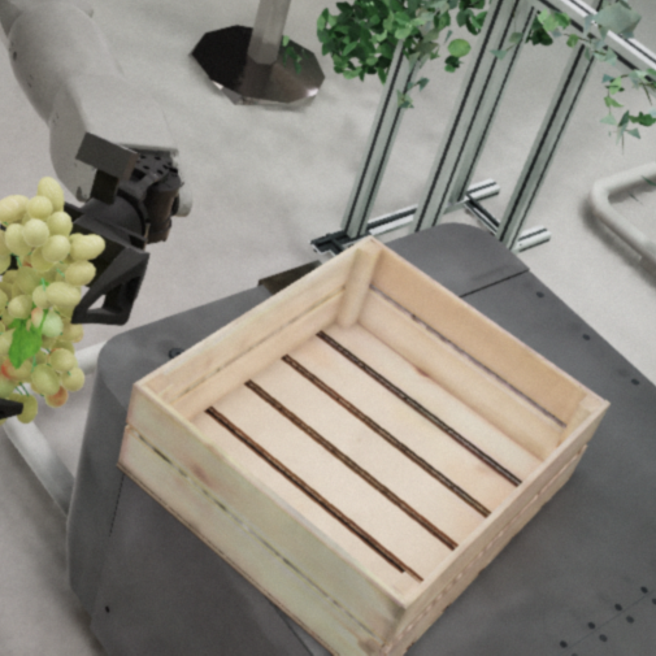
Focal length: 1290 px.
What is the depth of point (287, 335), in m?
1.63
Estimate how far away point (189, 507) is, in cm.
141.0
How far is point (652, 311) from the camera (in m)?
2.74
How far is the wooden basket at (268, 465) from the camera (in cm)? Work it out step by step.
Actual span ≈ 40.1 cm
Edge pixels: (232, 321), (498, 552)
Span in pixels = √((498 - 232)² + (552 - 321)²) = 352 px
Depth = focal length · actual span / span in pixels = 1290 · 40.1 / 352 = 147.0 cm
